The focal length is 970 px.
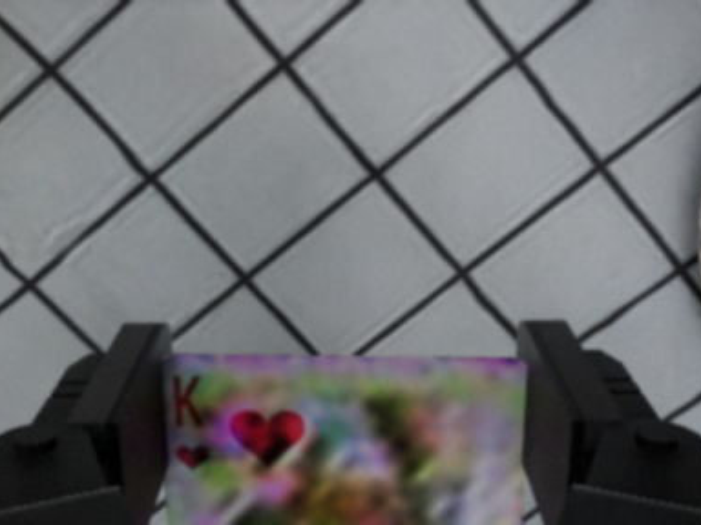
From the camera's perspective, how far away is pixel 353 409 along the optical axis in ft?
0.490

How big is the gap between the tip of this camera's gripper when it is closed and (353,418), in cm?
0.7

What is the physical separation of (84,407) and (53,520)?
0.118ft

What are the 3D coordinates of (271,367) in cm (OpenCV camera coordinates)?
(-1.2, 1.6, 14.7)

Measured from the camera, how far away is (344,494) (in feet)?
0.505

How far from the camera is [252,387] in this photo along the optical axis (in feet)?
0.485

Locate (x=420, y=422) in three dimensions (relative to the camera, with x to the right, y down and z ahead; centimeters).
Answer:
(1.1, 2.5, 15.0)

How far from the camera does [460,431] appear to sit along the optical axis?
151 mm

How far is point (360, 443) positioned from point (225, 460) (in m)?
0.021

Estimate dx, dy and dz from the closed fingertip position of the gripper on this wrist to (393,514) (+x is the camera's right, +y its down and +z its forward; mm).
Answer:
(8, 21, 1)

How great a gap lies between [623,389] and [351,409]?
41 mm

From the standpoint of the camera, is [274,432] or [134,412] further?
[274,432]

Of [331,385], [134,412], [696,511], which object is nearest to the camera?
[696,511]

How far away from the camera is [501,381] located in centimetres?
14.8

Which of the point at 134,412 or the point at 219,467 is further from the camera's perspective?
the point at 219,467

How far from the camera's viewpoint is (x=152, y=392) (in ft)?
0.457

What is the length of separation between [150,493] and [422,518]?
4.5 cm

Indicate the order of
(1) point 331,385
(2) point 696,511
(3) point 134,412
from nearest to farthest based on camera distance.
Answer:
(2) point 696,511 < (3) point 134,412 < (1) point 331,385

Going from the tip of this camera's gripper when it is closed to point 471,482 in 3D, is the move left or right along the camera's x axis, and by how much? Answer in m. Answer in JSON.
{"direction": "right", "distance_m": 0.020}

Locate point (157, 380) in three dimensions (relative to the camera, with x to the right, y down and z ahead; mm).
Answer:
(-29, 18, 144)

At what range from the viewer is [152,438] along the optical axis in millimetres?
139

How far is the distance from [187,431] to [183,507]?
0.045 feet

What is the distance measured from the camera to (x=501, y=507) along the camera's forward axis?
0.508 feet

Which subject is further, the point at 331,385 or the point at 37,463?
the point at 331,385

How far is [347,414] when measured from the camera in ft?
0.491
